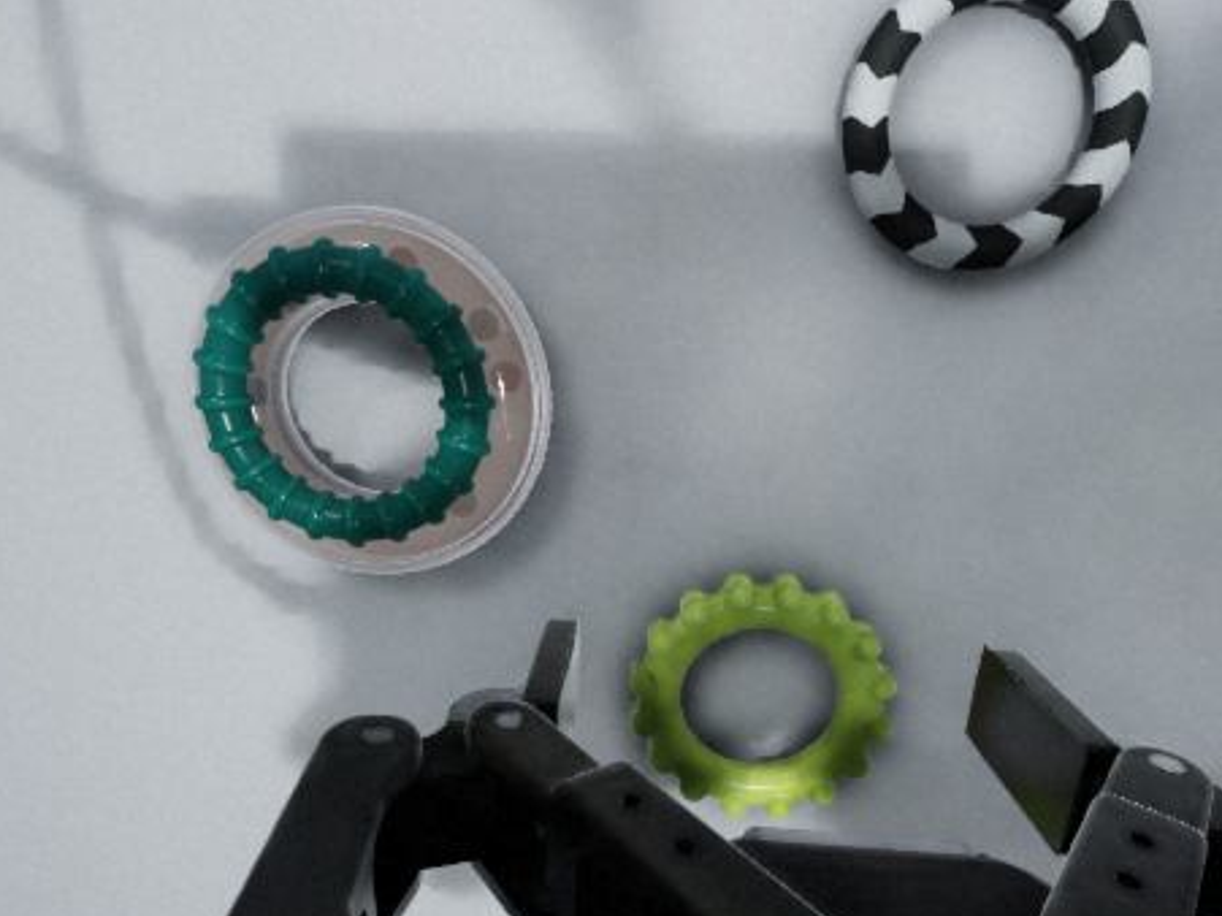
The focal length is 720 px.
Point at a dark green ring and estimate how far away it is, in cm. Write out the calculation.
Position in the image: (359, 275)
Opposite edges: (268, 250), (416, 530)
Size in the image = √((416 − 268)² + (530 − 250)²) = 317 px
True size ≈ 6.2 cm
Distance from the camera = focal length × true size ÷ size in the image = 720 × 6.2 ÷ 317 = 14.1 cm
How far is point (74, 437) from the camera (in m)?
0.187
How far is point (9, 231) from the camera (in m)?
0.174
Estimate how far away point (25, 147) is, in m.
0.168
